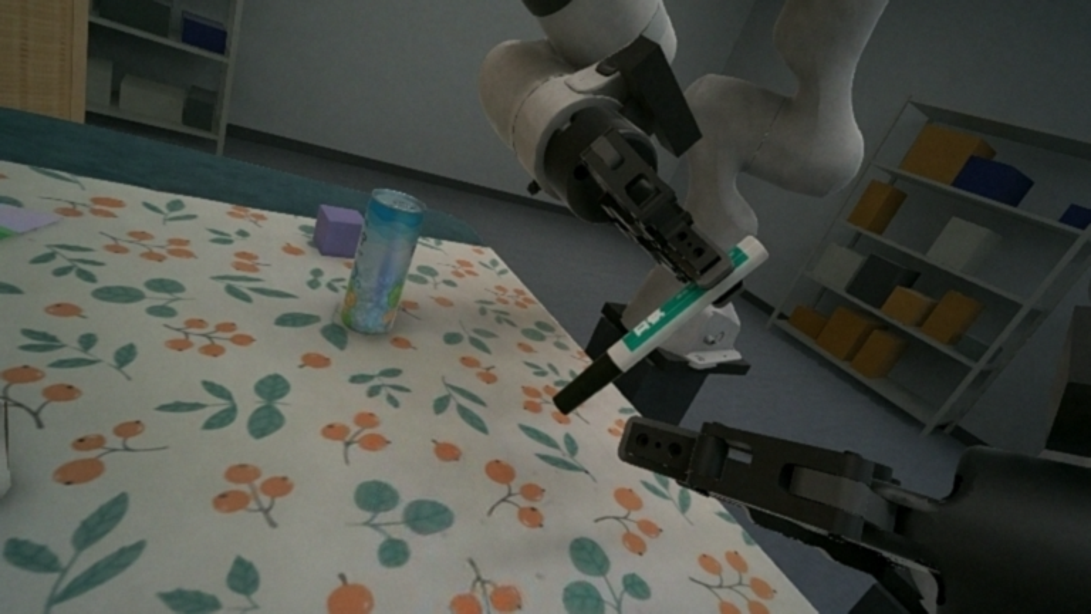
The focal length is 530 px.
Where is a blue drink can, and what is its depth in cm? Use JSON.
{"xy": [391, 246], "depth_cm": 51.6}
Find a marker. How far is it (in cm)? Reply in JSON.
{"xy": [659, 326], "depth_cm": 29.5}
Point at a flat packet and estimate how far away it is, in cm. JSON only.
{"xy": [9, 215], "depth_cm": 50.6}
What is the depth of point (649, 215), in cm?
29.7
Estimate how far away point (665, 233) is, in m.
0.302
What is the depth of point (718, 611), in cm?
40.2
